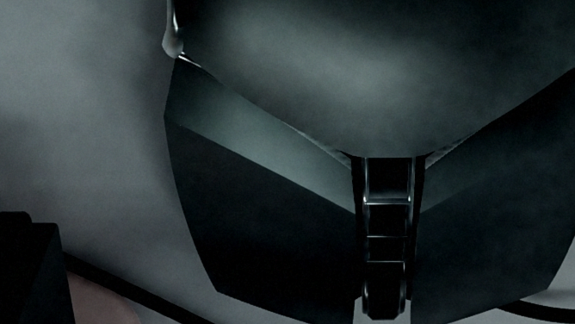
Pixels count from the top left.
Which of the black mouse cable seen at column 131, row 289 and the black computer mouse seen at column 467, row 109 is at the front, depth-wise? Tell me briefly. The black computer mouse, by the look of it.
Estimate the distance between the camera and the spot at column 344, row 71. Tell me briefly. About 13.9 cm from the camera.
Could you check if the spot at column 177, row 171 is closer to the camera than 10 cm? no
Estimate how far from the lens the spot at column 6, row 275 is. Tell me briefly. Roughly 11.7 cm.
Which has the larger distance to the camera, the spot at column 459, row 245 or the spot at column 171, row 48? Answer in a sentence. It's the spot at column 459, row 245.
